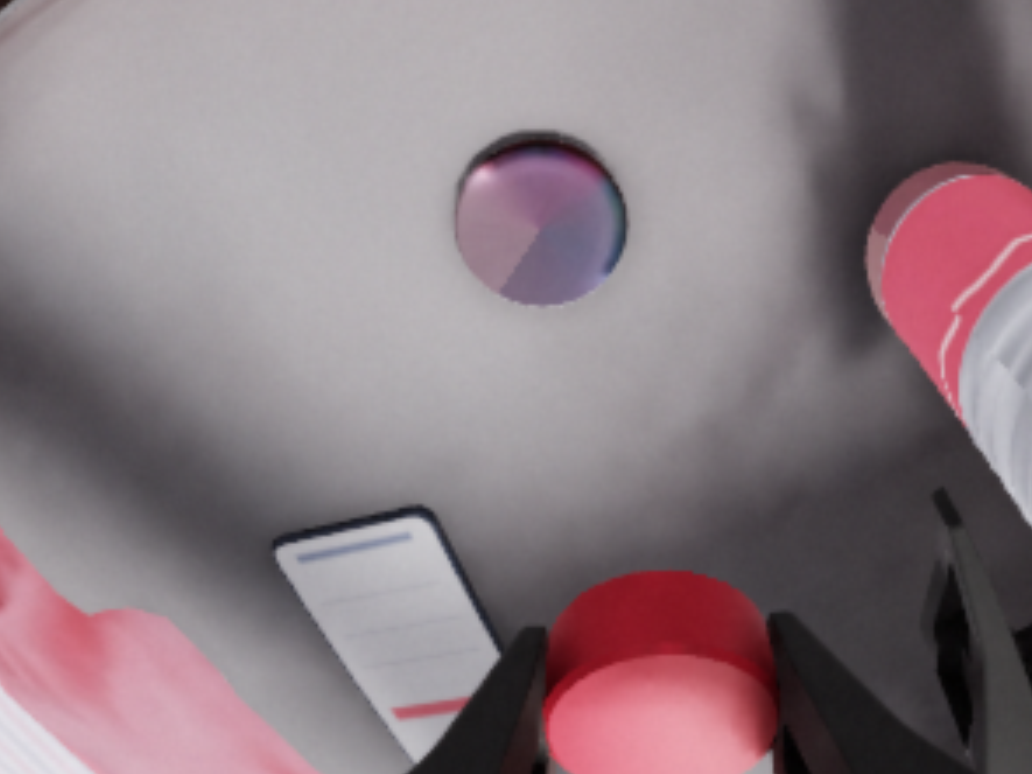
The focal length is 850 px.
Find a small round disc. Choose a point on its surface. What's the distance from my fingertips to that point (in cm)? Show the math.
Where the fingertips would meet: pixel (658, 653), depth ≈ 10.7 cm
Small round disc: pixel (543, 211), depth ≈ 26.0 cm
Forward = object depth - fingertip depth = 26.0 - 10.7 = 15.3 cm
Right of the fingertips ≈ -2.5 cm
Down from the fingertips ≈ -7.8 cm
Straight-line distance = √(forward² + right² + down²) = √(15.3² + (-2.5)² + (-7.8)²) = 17.4 cm
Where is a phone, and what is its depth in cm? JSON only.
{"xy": [355, 590], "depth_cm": 32.9}
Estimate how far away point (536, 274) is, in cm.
26.9
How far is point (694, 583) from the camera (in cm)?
10.1
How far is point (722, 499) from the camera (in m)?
0.315
